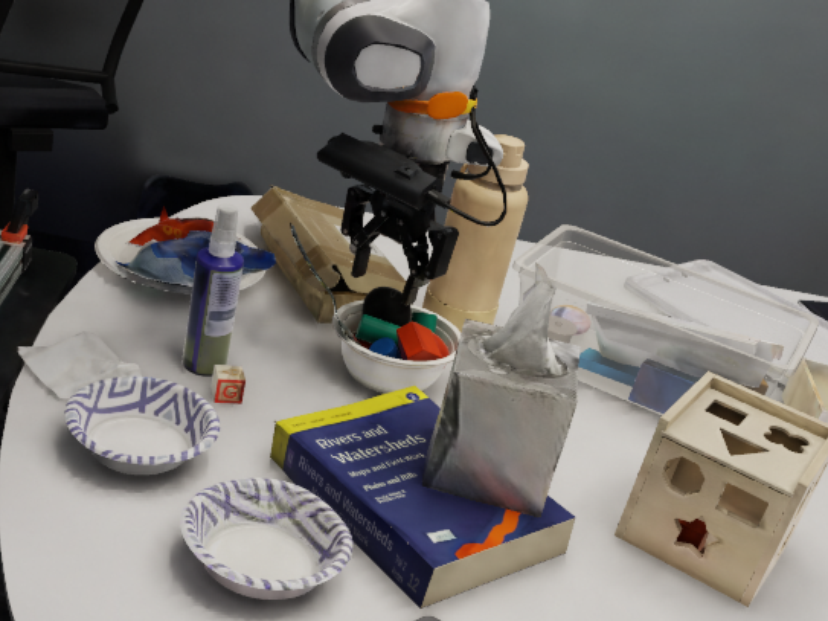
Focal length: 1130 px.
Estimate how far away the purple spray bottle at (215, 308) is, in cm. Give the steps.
True size ≈ 5.0 cm
Edges: (190, 305), (236, 311)
Size in pixels = √((236 − 190)² + (311 − 305)²) = 46 px
Depth = focal length × true size / size in pixels = 1130 × 5.0 / 46 = 122.8 cm
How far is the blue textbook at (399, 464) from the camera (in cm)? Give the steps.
True size ≈ 24.5 cm
Edges: (340, 405), (509, 575)
Size in pixels = √((509 − 340)² + (575 − 405)²) = 240 px
Depth = focal length × true size / size in pixels = 1130 × 24.5 / 240 = 115.4 cm
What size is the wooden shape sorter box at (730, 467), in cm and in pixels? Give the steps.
True size ≈ 19.7 cm
Edges: (679, 570), (766, 396)
Size in pixels = √((766 − 679)² + (570 − 396)²) = 195 px
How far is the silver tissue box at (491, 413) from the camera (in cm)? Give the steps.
True size ≈ 11.4 cm
Edges: (442, 399), (566, 435)
Size in pixels = √((566 − 442)² + (435 − 399)²) = 129 px
Depth = focal length × true size / size in pixels = 1130 × 11.4 / 129 = 99.9 cm
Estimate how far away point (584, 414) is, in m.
1.328
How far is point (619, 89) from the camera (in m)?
2.744
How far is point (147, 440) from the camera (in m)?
1.125
